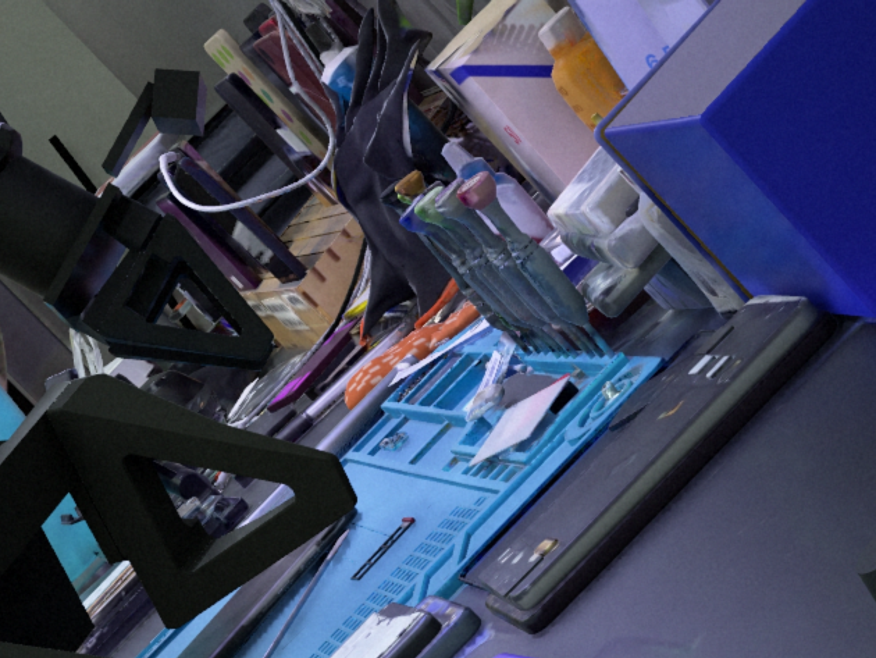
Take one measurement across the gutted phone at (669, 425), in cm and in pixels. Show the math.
Physical span ~ 16.6 cm
Edge pixels: (499, 599), (796, 296)
Span in pixels = sqrt((796 - 499)**2 + (599 - 296)**2) = 424 px
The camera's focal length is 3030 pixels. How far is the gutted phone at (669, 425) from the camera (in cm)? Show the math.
Distance = focal length * physical span / span in pixels = 3030 * 16.6 / 424 = 118.6 cm
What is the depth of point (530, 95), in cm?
178.4
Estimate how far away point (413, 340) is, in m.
1.817
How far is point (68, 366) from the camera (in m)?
3.240
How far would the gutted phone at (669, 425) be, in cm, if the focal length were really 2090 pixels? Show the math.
Distance = focal length * physical span / span in pixels = 2090 * 16.6 / 424 = 81.8 cm
